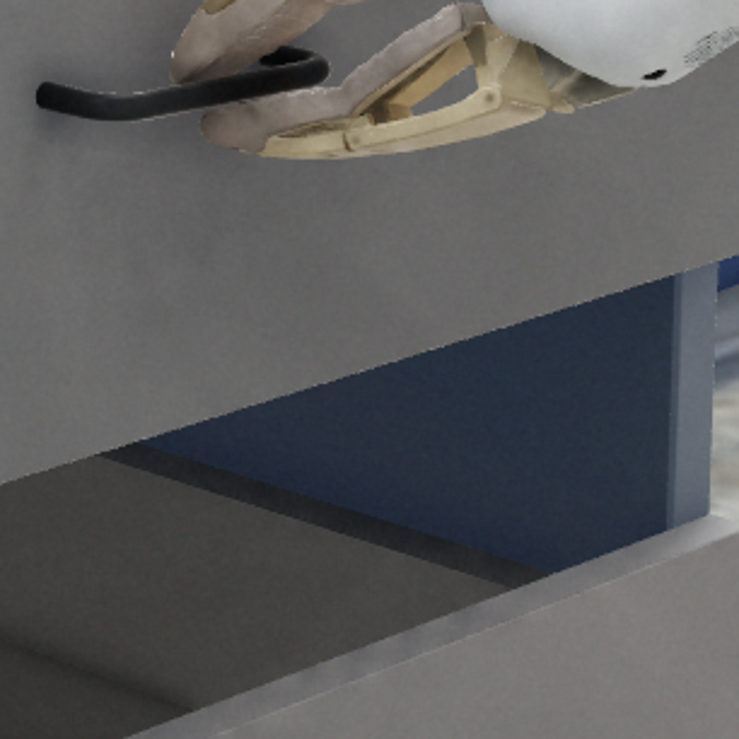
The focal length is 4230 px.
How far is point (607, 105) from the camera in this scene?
1354mm

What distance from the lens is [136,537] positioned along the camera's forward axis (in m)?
1.611

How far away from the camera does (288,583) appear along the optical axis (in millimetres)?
1560

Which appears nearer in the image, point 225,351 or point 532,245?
point 225,351

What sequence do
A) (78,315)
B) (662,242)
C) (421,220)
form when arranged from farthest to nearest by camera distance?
(662,242) → (421,220) → (78,315)

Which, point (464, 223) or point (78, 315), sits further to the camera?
point (464, 223)

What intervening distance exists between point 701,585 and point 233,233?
291mm

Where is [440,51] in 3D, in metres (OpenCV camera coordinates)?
(0.019, -0.087, 1.153)

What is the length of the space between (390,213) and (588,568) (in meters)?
0.193

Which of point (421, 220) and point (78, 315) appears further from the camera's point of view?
point (421, 220)

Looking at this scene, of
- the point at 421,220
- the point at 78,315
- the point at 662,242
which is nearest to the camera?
the point at 78,315

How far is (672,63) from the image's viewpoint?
1.134m

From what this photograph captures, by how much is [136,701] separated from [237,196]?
424 mm

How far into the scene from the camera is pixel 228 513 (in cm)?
157.4

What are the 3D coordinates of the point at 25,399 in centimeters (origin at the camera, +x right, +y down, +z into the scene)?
(-9.6, 0.8, 118.7)

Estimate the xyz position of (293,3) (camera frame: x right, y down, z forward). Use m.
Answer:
(-0.021, -0.101, 1.165)

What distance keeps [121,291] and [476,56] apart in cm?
13.0

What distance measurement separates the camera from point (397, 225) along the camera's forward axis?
1.290 m

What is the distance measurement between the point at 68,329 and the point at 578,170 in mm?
223

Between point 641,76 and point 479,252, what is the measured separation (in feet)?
0.642

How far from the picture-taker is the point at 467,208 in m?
1.313

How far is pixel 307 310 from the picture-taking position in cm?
126.8

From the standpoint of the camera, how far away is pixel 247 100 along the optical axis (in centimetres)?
118.6
